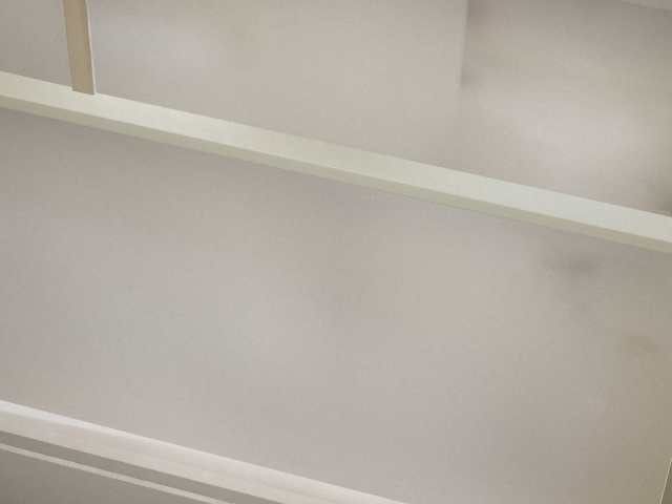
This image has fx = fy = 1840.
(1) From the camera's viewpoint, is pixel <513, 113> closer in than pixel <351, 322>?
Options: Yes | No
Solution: Yes
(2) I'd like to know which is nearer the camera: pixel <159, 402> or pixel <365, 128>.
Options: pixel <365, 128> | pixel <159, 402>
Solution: pixel <365, 128>
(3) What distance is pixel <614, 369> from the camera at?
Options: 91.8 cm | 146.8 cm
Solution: 91.8 cm
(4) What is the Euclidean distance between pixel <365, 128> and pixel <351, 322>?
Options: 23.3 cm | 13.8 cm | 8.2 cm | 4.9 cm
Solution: 13.8 cm
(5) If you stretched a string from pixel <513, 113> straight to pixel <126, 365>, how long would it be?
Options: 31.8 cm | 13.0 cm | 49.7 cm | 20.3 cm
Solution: 31.8 cm
